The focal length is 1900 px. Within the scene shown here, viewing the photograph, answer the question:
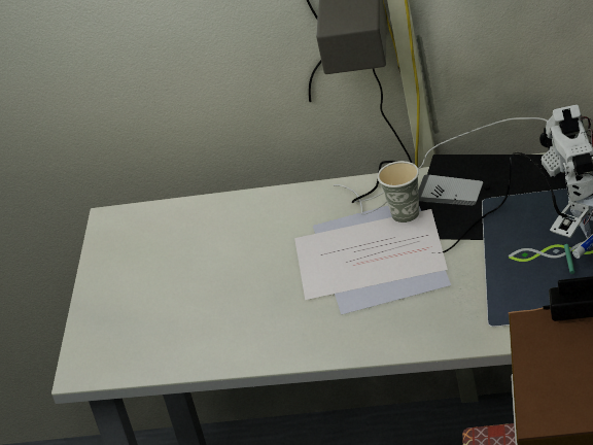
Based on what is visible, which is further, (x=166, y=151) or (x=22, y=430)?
(x=22, y=430)

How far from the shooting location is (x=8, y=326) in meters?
4.341

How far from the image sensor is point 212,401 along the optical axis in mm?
4460

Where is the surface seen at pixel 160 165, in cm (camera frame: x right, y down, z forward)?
(-29.0, -12.2, 403.3)

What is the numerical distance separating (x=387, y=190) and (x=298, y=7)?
0.408m

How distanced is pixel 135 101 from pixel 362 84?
0.474 m

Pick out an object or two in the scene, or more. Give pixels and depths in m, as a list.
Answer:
- white printed paper sheet [399,248]: 3.700 m
- grey rectangular panel [464,196]: 3.791 m
- pale lavender paper sheet [399,289]: 3.604 m

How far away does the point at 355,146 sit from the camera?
3.978 metres

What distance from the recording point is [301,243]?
377.1 centimetres

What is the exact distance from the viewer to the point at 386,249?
145.86 inches

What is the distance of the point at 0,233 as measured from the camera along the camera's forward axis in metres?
4.170

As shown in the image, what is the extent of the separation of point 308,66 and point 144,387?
0.768 metres

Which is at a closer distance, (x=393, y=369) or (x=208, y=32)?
(x=393, y=369)

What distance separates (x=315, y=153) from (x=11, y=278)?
77.3 centimetres

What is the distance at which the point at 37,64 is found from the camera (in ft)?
12.746

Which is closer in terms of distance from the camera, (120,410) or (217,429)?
(120,410)

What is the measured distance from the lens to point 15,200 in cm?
411.0

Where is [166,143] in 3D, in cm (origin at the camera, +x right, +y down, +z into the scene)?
(-27.4, -16.6, 399.6)
